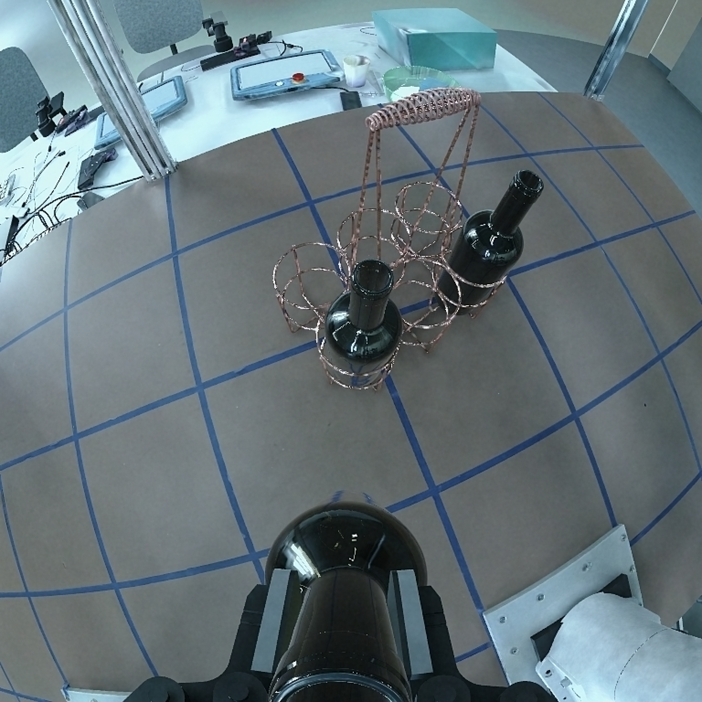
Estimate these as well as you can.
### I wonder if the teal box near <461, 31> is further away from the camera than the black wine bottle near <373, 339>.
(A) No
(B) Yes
(B)

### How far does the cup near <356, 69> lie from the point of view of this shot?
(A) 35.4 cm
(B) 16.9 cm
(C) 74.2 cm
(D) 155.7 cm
(C)

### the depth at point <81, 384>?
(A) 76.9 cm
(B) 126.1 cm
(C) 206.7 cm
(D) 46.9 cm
(D)

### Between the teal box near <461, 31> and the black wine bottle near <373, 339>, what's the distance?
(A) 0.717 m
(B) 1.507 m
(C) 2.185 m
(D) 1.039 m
(D)

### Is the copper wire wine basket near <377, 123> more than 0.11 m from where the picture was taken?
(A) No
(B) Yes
(B)

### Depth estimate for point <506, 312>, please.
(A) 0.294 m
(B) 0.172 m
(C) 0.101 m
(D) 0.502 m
(D)

